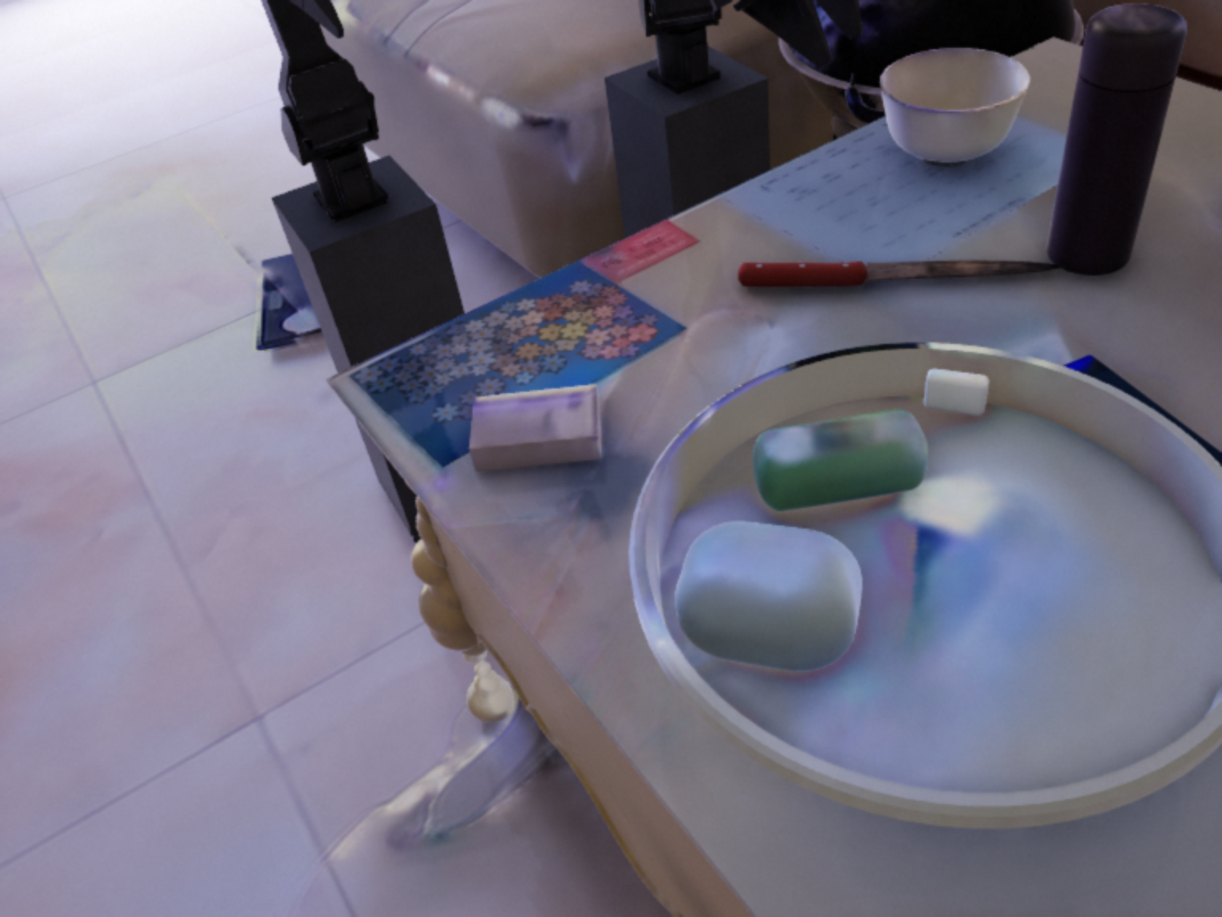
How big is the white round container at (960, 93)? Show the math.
Real size ≈ 11.4 cm
Edge pixels: (884, 107), (1019, 107)
Apparent size = 1019 - 884 = 135 px
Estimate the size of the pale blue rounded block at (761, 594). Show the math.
Real size ≈ 8.8 cm
Edge pixels: (678, 581), (858, 609)
Apparent size = sqrt((858 - 678)^2 + (609 - 581)^2) = 182 px
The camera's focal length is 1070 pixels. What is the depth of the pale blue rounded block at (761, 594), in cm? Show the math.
Depth = focal length * real size / apparent size = 1070 * 8.8 / 182 = 51.7 cm
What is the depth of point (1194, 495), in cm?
57.1
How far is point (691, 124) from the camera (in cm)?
122.2
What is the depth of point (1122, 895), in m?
0.50
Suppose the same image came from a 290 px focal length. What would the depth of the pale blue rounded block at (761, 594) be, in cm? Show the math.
Depth = focal length * real size / apparent size = 290 * 8.8 / 182 = 14.0 cm
